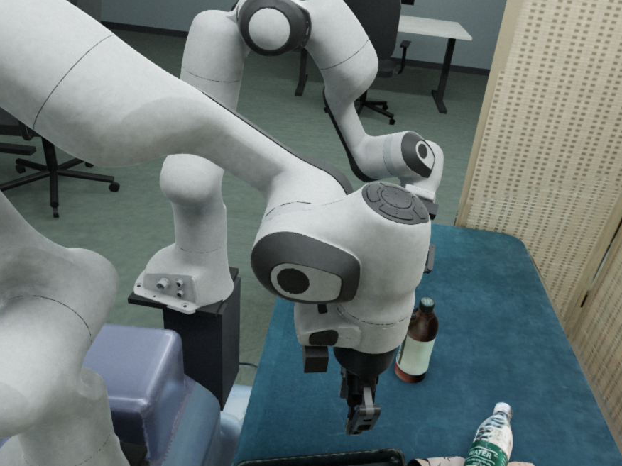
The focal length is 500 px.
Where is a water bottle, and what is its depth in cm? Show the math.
Location: (485, 452)
Opposite edges: (473, 439), (511, 452)
Apparent span = √((511 − 473)² + (452 − 439)²) = 40 px
Physical span ≈ 6.6 cm
Distance from the camera = focal length × physical span ÷ apparent span = 500 × 6.6 ÷ 40 = 82.5 cm
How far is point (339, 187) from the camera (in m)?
0.575
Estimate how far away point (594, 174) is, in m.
1.492
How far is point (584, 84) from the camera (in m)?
1.373
